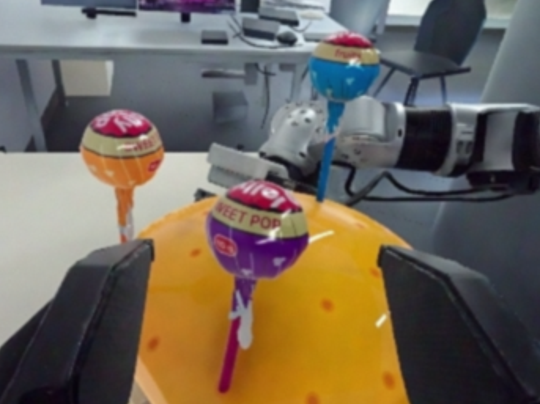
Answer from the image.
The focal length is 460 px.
Tell me the gap between the fingertips and the blue lollipop located at 348,65. Give it in inches. Roughly is fine.
4

Sideways move to line up with pixel 312,233, please. Give it in inches. Roughly is fine.
1 to the right

How deep is the orange lollipop located at 137,150 relative to the fingertips, in the gripper's pointing direction? Give it in inches. Roughly is fine.
2

Quick sanity check: is pixel 158,376 closer than 6 in to the end effector tips? True or false?
True

